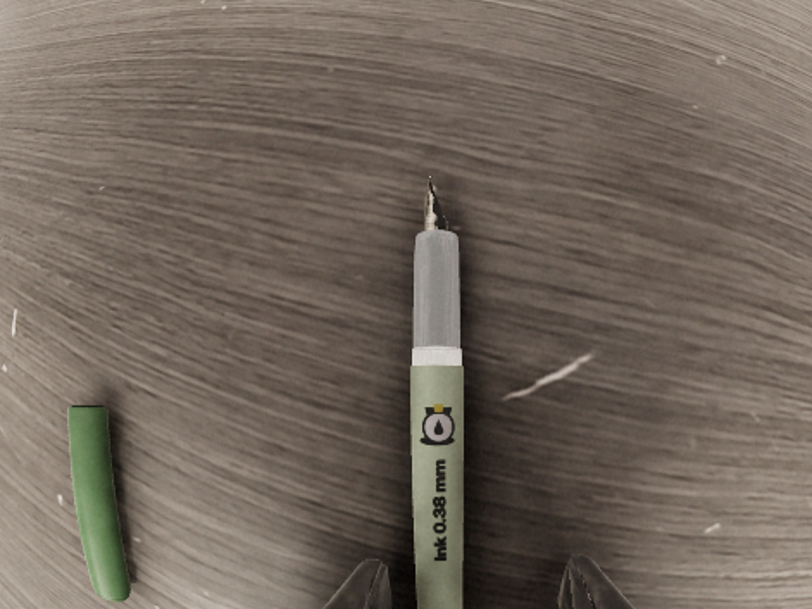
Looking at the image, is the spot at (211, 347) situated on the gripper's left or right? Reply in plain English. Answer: In the photo, the spot at (211, 347) is found to the left of the gripper.
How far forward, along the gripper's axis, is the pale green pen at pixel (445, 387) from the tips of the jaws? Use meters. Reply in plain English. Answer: Moving straight along its axis, the tool tip reaches the level of the pale green pen at pixel (445, 387) after 0.022 meters.
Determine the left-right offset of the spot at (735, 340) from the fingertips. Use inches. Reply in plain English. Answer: The side-to-side move that centers the gripper on the spot at (735, 340) is 2.8 inches to the right.
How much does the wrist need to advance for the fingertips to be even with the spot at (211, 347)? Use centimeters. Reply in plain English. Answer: In the gripper's forward direction, the gap from the tips to the spot at (211, 347) measures 3.7 centimeters.
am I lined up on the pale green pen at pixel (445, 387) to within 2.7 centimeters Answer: no
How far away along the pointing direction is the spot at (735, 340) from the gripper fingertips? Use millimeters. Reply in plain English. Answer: Projected onto the approach axis, the distance from the fingertips to the spot at (735, 340) comes to 36 millimeters.
